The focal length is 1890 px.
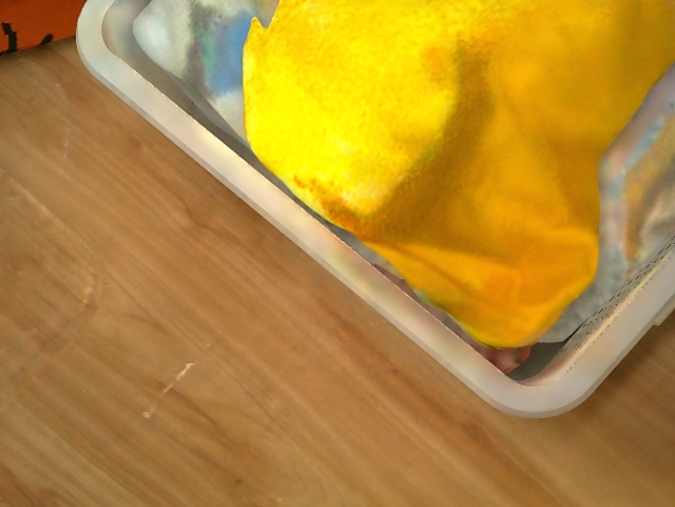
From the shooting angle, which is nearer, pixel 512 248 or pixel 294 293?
pixel 512 248

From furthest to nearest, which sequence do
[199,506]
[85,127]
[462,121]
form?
[85,127]
[199,506]
[462,121]

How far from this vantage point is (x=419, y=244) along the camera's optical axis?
96.2 cm

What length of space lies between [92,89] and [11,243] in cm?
10.7

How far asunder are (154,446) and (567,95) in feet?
0.980

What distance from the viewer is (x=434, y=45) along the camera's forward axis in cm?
94.8

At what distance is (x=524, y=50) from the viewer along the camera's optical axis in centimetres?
94.3

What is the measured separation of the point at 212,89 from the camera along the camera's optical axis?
3.344ft

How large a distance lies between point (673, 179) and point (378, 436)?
0.699 ft

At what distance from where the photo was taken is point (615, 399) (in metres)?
1.037

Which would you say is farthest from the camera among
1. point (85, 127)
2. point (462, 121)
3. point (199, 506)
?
point (85, 127)

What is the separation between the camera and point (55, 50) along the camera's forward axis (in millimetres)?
1138

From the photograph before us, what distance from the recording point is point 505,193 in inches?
37.71

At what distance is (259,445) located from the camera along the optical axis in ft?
3.407

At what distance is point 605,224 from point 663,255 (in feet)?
0.112

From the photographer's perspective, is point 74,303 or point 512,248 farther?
point 74,303

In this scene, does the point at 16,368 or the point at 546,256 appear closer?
the point at 546,256

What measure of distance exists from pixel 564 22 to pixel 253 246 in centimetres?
23.9

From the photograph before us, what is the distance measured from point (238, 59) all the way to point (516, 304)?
0.200 meters

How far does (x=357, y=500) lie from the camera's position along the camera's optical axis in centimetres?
102.4

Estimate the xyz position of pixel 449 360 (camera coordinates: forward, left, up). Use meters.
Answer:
(0.941, -0.056, -0.053)

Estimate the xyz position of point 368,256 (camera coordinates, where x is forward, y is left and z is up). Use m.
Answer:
(1.018, -0.017, -0.001)

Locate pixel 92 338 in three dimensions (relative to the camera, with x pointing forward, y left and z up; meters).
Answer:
(1.067, 0.138, -0.048)
